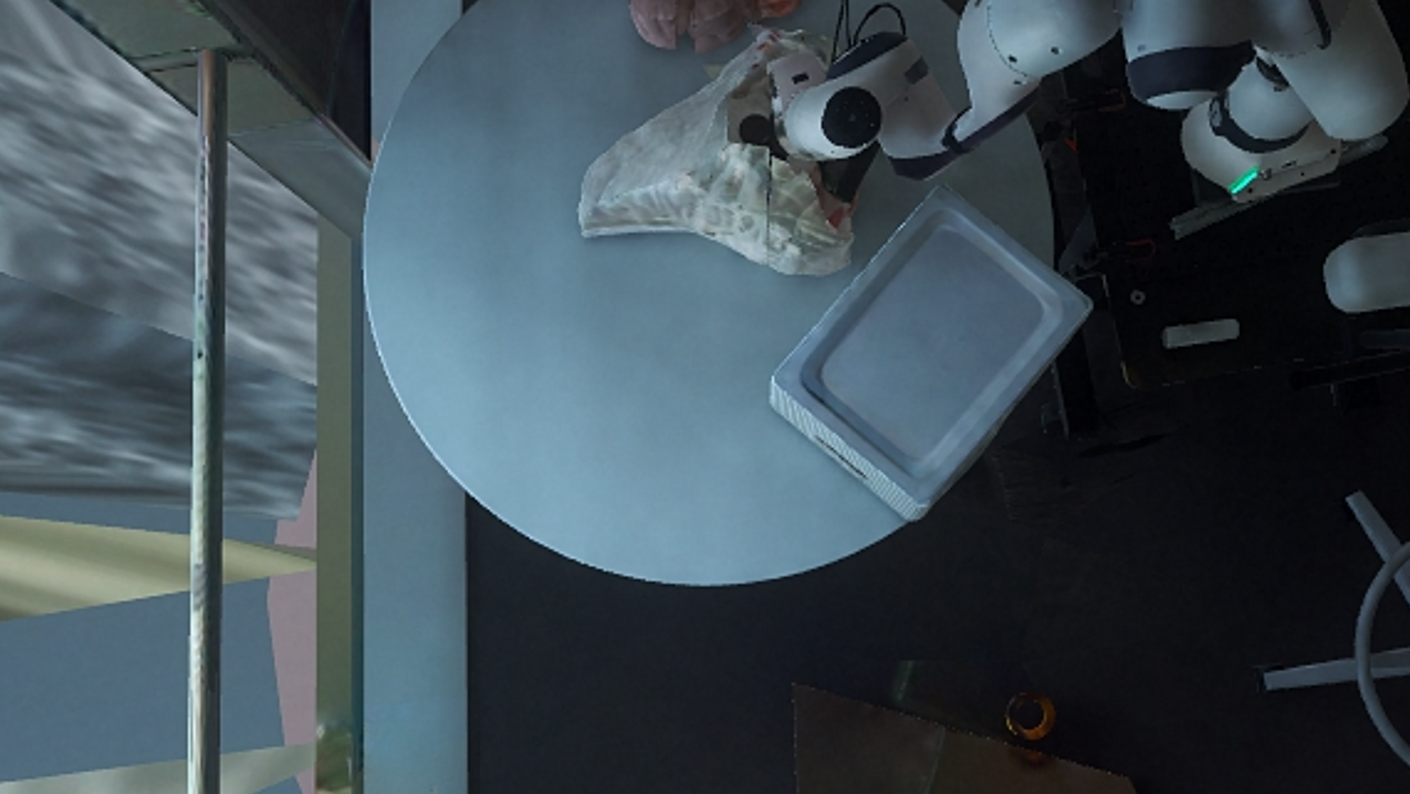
<question>Roughly how far is the storage box at <909, 312> from the white rounded box at <1366, 270> in the actual scene (feet)? Roughly is fine. Return JSON.</question>
<answer>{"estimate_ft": 2}</answer>
<question>2 ft wide hole, the storage box at <909, 312> pass or not
Return JSON.</question>
<answer>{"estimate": true}</answer>
